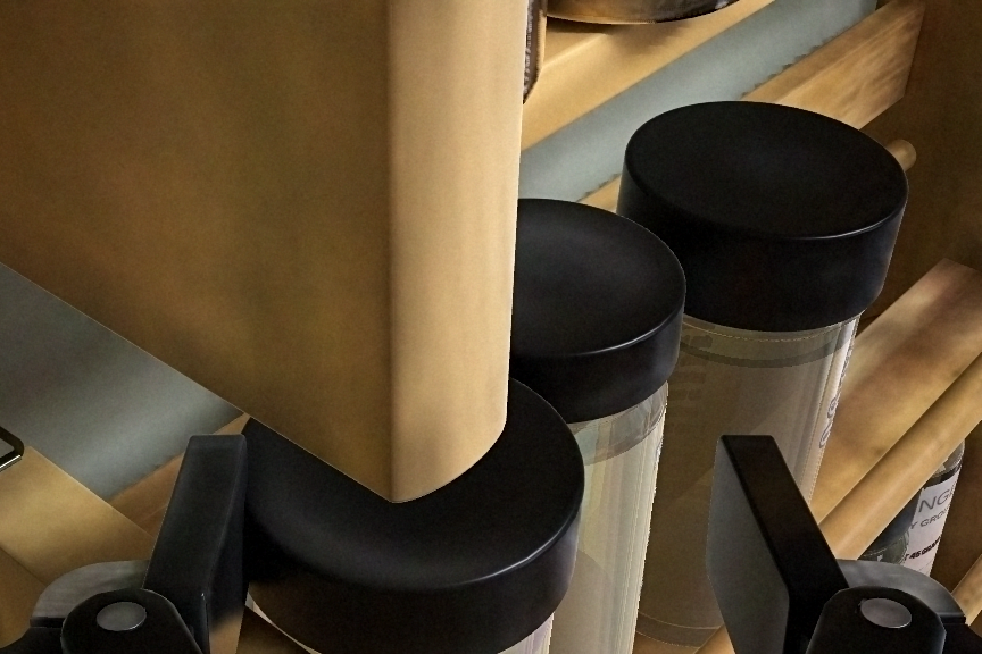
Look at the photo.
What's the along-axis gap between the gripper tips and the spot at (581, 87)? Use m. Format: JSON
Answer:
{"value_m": 0.010}
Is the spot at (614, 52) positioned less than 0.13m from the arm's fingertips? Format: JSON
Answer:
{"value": true}
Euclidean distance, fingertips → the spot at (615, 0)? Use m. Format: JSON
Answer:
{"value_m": 0.065}
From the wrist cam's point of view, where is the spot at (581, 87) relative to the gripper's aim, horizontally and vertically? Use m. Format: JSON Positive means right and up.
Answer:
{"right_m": 0.013, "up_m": 0.051}
